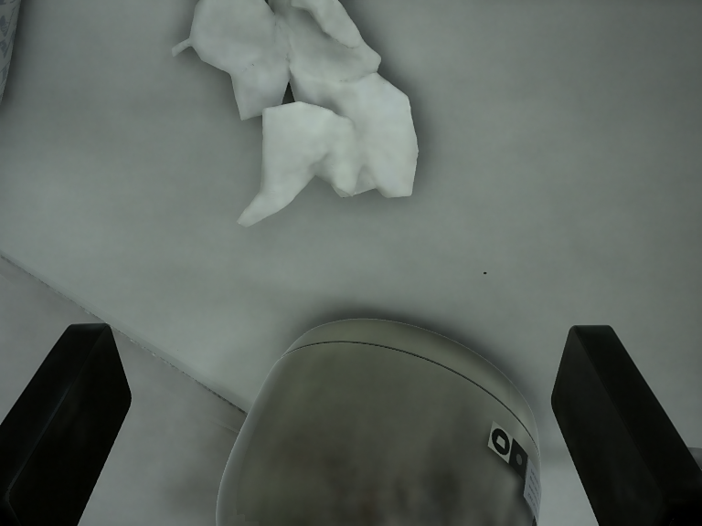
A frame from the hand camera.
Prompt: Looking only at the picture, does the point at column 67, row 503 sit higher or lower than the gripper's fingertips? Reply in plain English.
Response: The point at column 67, row 503 is lower in the picture.

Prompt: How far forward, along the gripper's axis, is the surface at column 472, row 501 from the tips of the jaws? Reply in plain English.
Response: About 1.8 inches along the axis.

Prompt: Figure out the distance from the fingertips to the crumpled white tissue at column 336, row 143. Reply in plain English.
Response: The fingertips are 3.6 inches from the crumpled white tissue.

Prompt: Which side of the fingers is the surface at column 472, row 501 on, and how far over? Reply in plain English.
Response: That's 2.1 inches to the right.

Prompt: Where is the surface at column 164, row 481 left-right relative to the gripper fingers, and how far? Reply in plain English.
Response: Roughly 4.9 inches to the left for the surface at column 164, row 481.

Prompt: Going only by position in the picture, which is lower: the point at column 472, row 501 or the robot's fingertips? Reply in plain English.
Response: In the picture, the point at column 472, row 501 appears lower than the robot's fingertips.

